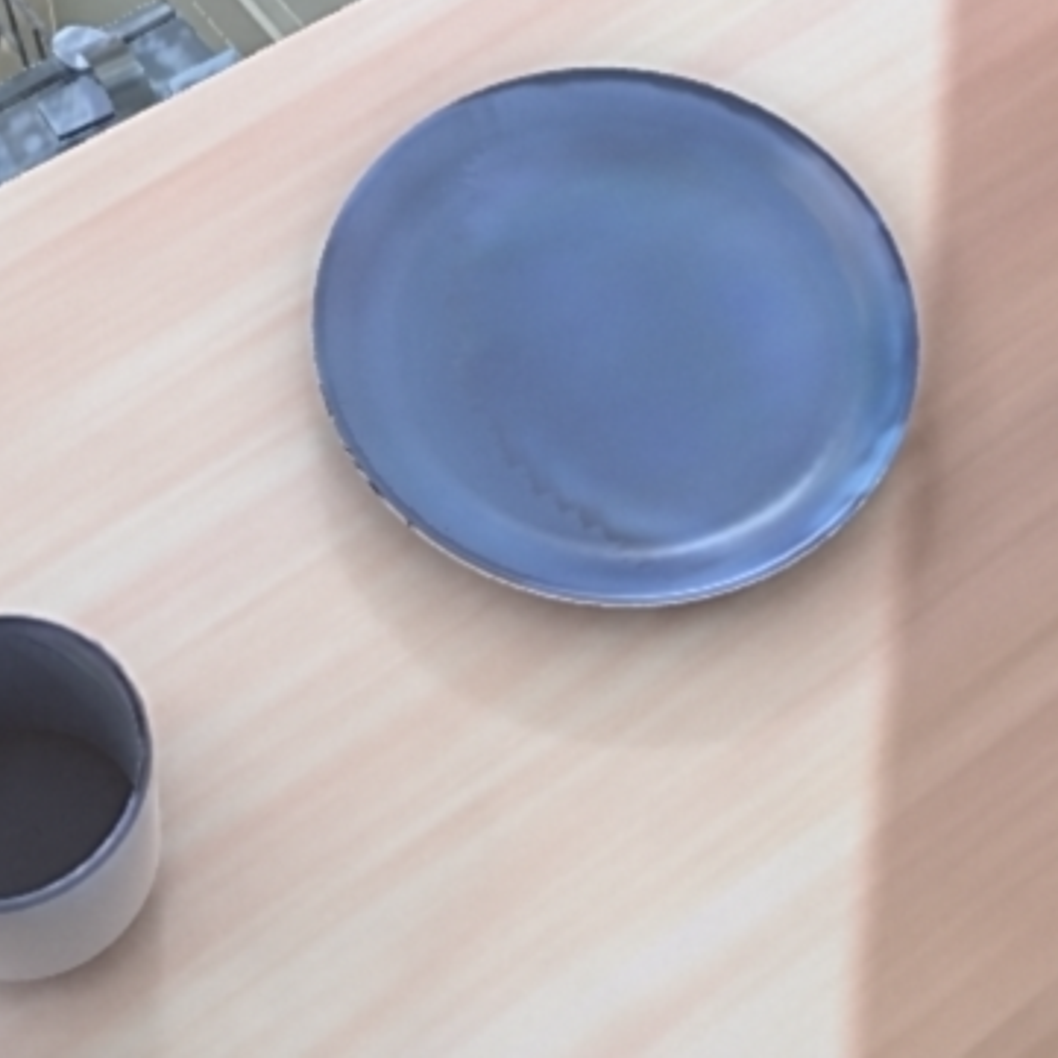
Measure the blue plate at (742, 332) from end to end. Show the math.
Physical span ≈ 20.7 cm
Edges: (313, 337), (920, 337)
Span in pixels = 920 - 313 = 607 px
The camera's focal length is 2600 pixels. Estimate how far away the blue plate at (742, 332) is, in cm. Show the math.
Depth = focal length * physical span / span in pixels = 2600 * 20.7 / 607 = 88.7 cm
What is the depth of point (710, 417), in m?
0.89
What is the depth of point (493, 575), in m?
0.84
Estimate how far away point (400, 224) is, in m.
0.92
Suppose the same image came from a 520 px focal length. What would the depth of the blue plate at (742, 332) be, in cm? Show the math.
Depth = focal length * physical span / span in pixels = 520 * 20.7 / 607 = 17.7 cm
